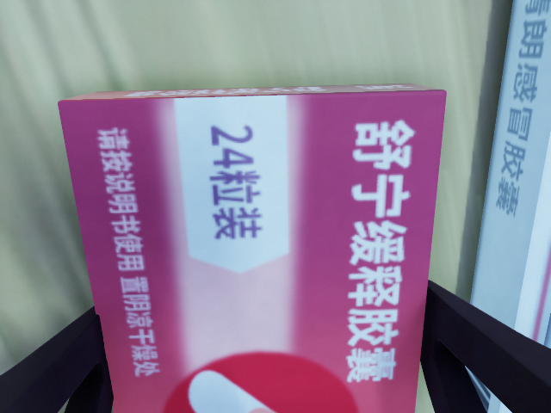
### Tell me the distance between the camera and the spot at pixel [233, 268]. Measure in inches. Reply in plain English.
In camera coordinates, the spot at pixel [233, 268] has a depth of 3.8 inches.

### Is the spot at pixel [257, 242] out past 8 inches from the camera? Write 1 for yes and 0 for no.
0

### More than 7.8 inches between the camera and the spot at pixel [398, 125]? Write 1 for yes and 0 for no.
0

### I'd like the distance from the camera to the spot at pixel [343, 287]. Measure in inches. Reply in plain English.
Seen from the camera, the spot at pixel [343, 287] lies at a depth of 3.9 inches.

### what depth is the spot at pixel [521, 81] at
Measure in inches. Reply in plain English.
The depth of the spot at pixel [521, 81] is 3.9 inches.

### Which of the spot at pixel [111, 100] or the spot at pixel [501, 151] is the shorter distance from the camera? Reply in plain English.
Between the spot at pixel [111, 100] and the spot at pixel [501, 151], the one closer to the camera is the spot at pixel [111, 100].

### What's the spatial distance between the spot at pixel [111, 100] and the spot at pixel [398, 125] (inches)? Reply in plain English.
The estimated distance from the spot at pixel [398, 125] to the spot at pixel [111, 100] is 2.2 inches.

